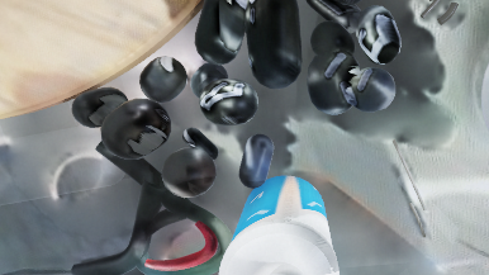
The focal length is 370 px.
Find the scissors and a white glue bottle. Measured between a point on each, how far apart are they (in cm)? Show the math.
Scissors: at (203, 261), depth ≈ 20.2 cm
White glue bottle: at (259, 246), depth ≈ 13.5 cm
Gap across the image ≈ 4.5 cm
Depth gap = 20.2 − 13.5 = 6.7 cm
Distance = √(gap across the image² + depth gap²) = √(4.5² + 6.7²) = 8.1 cm
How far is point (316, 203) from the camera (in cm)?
17.7
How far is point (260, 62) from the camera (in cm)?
16.9
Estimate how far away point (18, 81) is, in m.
0.17
